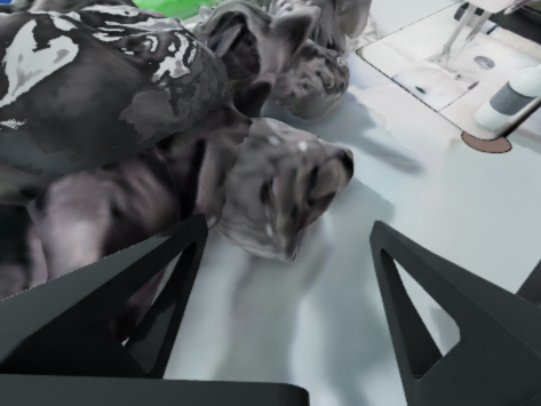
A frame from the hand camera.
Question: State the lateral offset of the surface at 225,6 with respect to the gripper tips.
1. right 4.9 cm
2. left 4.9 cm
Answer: 2

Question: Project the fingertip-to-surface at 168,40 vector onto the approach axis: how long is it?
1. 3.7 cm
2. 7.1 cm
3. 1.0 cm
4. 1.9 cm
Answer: 1

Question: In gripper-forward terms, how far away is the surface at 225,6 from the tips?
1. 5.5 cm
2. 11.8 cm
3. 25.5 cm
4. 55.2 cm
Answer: 2

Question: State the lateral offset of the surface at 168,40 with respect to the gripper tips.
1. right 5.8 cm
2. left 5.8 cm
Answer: 2

